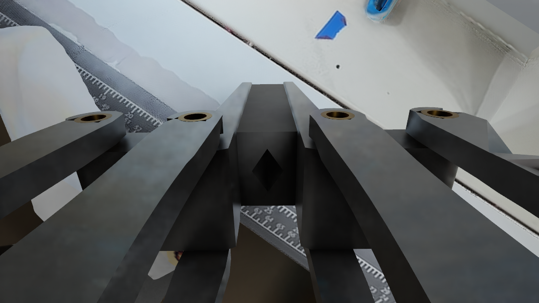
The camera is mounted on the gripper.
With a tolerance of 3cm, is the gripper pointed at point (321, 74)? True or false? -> false
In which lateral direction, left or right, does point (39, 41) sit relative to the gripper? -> left
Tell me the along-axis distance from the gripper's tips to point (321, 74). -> 11.3cm
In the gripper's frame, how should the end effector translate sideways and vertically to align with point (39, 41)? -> left by 16.5cm; up by 2.4cm
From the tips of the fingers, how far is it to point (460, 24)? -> 23.7cm
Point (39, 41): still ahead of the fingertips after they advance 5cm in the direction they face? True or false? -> true
